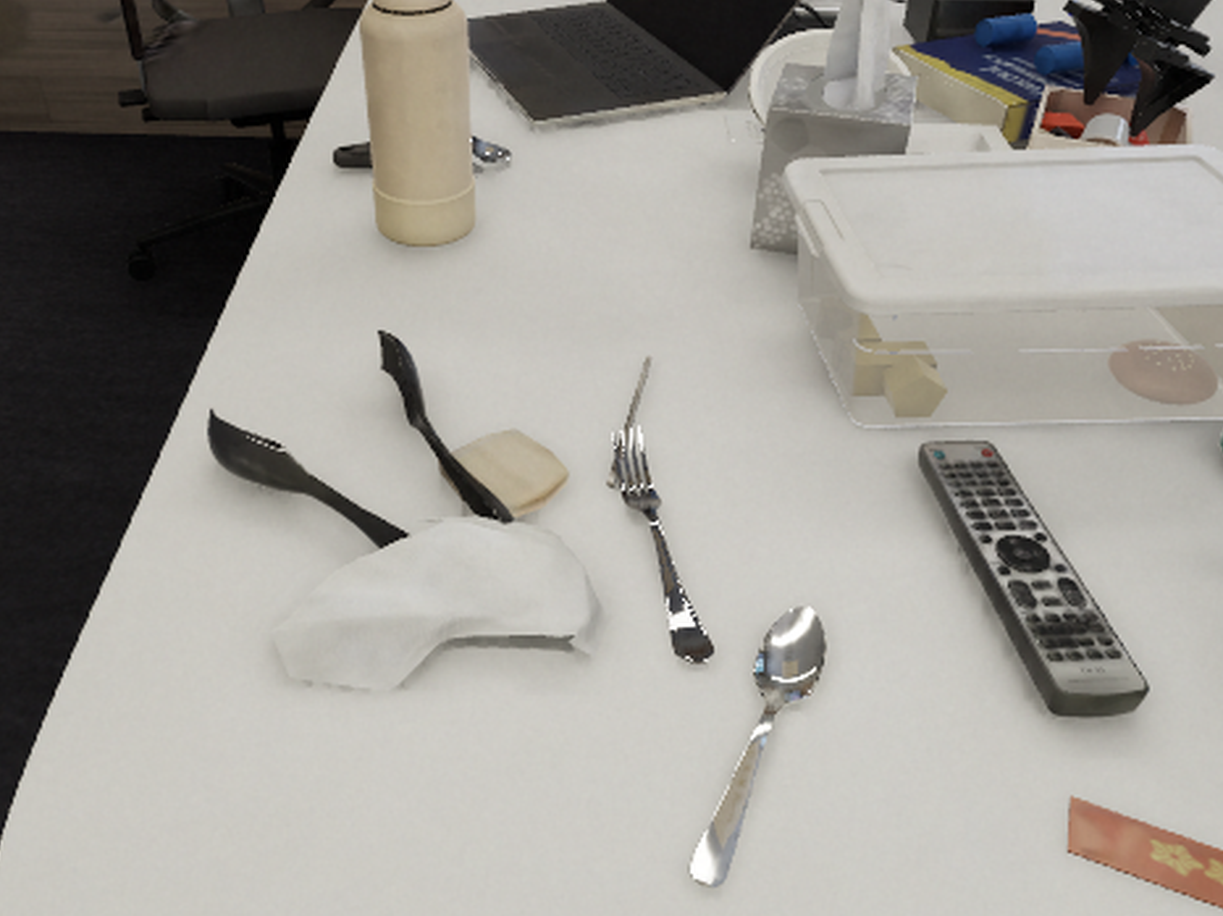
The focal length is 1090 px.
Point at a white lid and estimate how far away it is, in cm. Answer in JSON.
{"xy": [1119, 203], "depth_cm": 77.4}
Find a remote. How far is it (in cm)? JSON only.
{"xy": [1064, 620], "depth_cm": 59.2}
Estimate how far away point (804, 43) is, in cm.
108.2
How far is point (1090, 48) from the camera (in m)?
1.017
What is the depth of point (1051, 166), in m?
0.822
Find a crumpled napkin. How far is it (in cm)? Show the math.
Pixel: (350, 636)
Opposite edges: (278, 625), (587, 574)
Apparent size = √((587 - 278)² + (625 - 574)²) = 313 px
Actual size ≈ 17.2 cm
Depth = focal length × actual size / apparent size = 1090 × 17.2 / 313 = 59.9 cm
